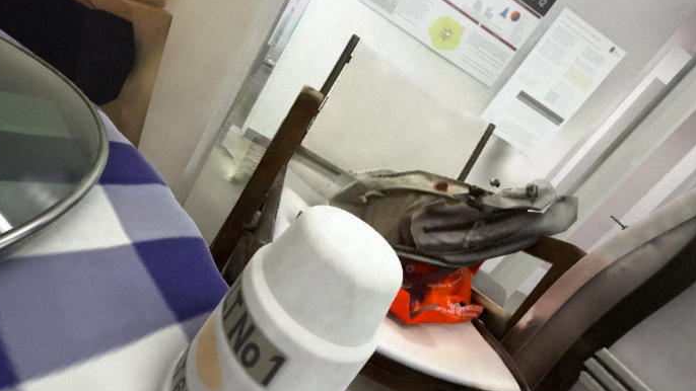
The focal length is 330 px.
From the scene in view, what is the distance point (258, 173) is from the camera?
1.486 feet

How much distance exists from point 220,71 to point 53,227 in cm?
87.0

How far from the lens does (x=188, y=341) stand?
110 mm

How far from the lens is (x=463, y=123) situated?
3.043 ft

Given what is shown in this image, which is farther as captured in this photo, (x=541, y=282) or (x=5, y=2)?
(x=541, y=282)

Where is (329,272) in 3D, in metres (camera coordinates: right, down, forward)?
(-0.005, 0.015, 0.070)

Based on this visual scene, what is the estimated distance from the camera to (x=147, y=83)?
68.5 cm

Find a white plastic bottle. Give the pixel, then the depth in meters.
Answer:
(285, 321), 0.071 meters

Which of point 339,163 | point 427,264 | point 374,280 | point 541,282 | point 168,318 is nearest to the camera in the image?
point 374,280

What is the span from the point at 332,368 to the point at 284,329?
13 mm

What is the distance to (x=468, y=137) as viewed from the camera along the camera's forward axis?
0.930 m

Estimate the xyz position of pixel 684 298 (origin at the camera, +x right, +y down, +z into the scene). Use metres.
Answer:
(0.428, 0.129, 0.506)

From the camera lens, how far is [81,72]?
0.397 meters

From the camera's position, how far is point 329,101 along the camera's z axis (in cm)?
82.5

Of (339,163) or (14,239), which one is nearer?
(14,239)

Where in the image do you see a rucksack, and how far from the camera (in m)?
(393, 202), 0.657 m

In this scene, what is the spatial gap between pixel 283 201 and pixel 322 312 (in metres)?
0.560

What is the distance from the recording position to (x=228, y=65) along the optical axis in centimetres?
85.9

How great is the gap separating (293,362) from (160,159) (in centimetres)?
104.9
